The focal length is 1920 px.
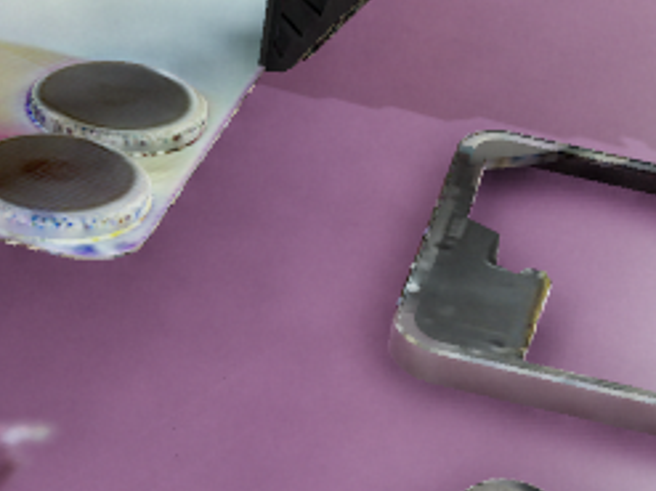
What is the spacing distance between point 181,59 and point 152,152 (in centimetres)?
3.1

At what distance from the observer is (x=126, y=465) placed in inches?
10.24

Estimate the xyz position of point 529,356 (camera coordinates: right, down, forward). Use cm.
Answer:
(3.1, 1.7, 29.5)

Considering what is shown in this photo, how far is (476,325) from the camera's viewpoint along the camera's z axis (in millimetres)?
291

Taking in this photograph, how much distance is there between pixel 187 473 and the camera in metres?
0.260

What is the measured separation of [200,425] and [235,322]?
0.027m

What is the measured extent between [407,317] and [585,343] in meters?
0.031

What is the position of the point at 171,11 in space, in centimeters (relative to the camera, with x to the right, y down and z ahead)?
(-2.4, -3.7, 30.5)

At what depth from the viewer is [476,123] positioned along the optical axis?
1.186 ft

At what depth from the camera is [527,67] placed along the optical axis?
38.5 centimetres

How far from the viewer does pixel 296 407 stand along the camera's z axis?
0.276 metres

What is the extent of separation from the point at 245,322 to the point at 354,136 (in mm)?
67

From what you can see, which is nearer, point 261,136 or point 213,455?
point 213,455

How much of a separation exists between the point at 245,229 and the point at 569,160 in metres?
0.066

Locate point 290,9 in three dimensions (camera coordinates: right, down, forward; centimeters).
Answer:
(-0.5, -3.5, 28.8)

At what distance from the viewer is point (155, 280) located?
301 mm

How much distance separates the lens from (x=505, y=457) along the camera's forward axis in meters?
0.272

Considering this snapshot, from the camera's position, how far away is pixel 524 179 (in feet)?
1.131
